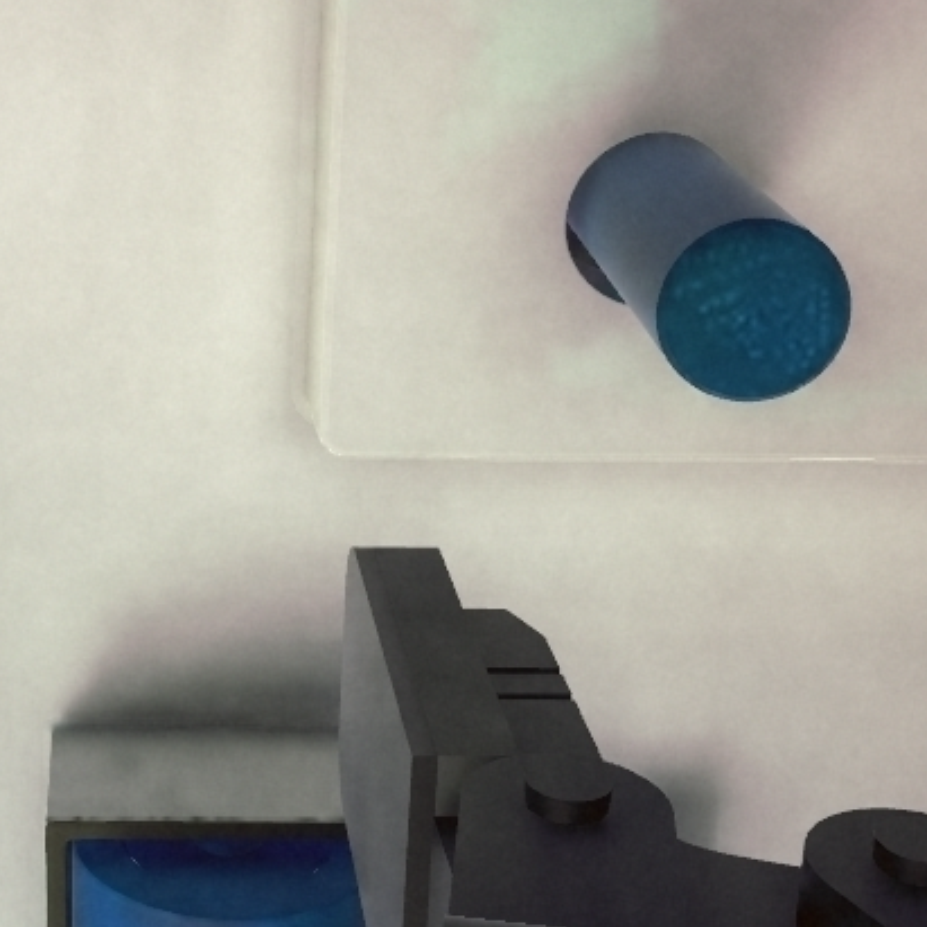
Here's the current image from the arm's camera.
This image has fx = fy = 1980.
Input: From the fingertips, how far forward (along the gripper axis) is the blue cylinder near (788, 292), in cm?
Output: The blue cylinder near (788, 292): 1.4 cm.
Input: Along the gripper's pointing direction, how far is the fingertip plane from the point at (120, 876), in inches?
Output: Close to 1.5 in.
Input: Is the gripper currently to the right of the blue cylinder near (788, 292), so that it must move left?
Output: No
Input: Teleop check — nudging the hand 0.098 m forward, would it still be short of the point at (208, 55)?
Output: No
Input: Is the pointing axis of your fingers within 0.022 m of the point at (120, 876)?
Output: No
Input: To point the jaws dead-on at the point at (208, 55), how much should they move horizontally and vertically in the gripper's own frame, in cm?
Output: It's 0.5 cm right and 4.0 cm up.
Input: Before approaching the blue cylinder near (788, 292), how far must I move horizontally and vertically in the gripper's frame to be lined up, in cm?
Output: You'd move 5.1 cm right and 2.7 cm up.
